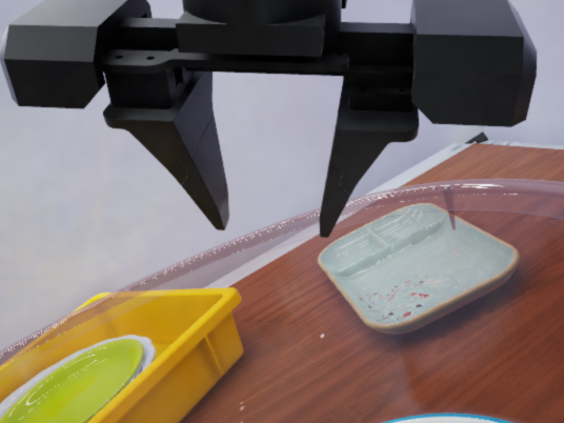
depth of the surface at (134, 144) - 72.2 centimetres.
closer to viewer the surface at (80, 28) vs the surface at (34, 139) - The surface at (80, 28).
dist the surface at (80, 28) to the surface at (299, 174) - 59.6 centimetres.
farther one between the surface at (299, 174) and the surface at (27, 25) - The surface at (299, 174).
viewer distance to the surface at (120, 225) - 73.0 centimetres.
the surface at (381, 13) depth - 81.0 centimetres.
